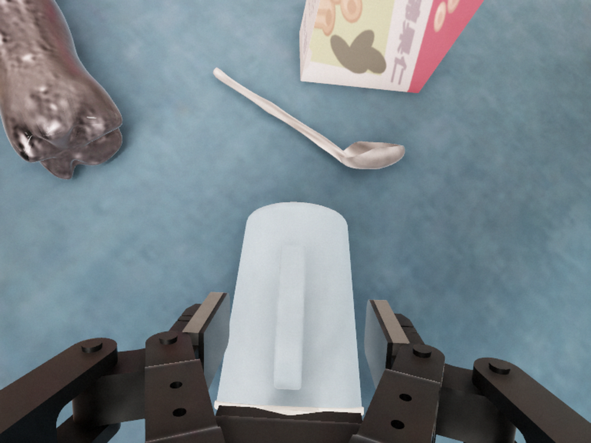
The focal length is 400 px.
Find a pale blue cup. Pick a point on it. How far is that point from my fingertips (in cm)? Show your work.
Where the fingertips would meet: pixel (296, 322), depth ≈ 15.2 cm
Pale blue cup: pixel (310, 274), depth ≈ 21.1 cm
Forward = object depth - fingertip depth = 21.1 - 15.2 = 5.9 cm
Right of the fingertips ≈ 0.7 cm
Down from the fingertips ≈ -1.1 cm
Total distance = √(forward² + right² + down²) = √(5.9² + 0.7² + (-1.1)²) = 6.0 cm
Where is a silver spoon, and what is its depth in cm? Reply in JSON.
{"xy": [379, 152], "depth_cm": 28.6}
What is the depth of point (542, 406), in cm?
8.8
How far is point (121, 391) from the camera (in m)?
0.104
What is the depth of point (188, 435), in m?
0.065
